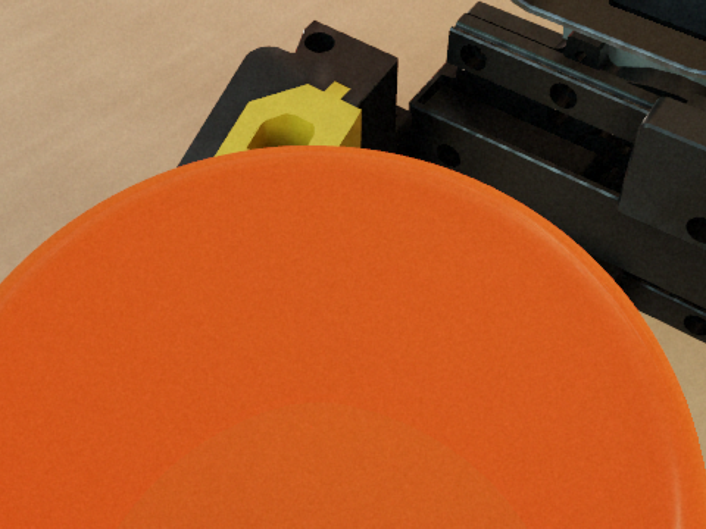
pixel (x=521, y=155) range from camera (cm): 22.5
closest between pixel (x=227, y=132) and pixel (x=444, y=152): pixel (x=227, y=132)
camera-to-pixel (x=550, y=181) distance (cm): 22.5
